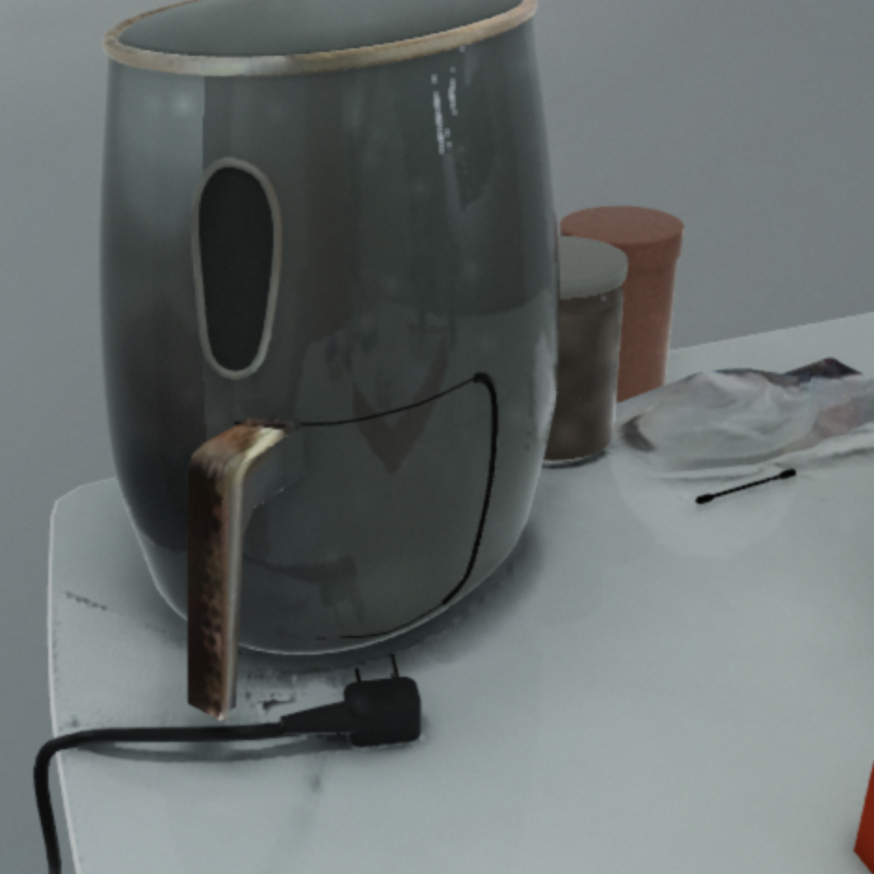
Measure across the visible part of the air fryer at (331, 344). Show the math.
Physical size ≈ 21.9 cm
Opposite edges: (102, 359), (559, 331)
Apparent size = √((559 − 102)² + (359 − 331)²) = 458 px
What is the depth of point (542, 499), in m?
0.761
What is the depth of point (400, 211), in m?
0.522
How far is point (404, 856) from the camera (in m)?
0.521
